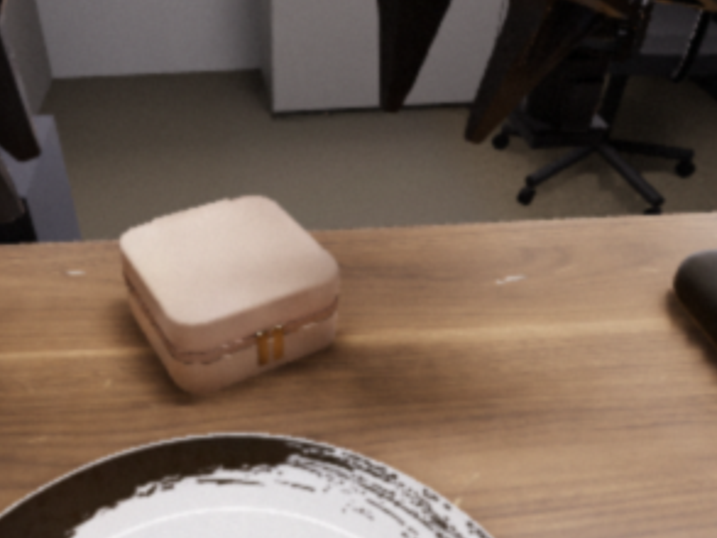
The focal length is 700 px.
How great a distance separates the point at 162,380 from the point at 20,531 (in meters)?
0.11

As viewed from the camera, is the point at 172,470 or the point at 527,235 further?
the point at 527,235

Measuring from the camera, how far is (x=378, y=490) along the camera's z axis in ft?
0.98

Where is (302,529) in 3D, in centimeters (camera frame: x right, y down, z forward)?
(-2.5, 11.3, 29.0)

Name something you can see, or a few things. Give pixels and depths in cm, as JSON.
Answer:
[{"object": "pink jewelry box", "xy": [236, 316], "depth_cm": 33.5}]

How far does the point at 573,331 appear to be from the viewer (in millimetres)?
416

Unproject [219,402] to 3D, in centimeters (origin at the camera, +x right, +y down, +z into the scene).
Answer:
(-7.3, 6.9, 34.9)

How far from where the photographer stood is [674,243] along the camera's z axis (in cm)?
49.8

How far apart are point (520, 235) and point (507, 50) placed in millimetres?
208

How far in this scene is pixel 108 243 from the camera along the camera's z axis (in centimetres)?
45.6

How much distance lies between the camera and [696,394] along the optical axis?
38.1cm

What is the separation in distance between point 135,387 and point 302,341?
92 millimetres

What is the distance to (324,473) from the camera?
305 millimetres

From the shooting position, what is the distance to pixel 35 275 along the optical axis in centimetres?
42.3

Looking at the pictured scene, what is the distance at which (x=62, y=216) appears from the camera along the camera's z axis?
611mm

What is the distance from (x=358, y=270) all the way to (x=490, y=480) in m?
0.17
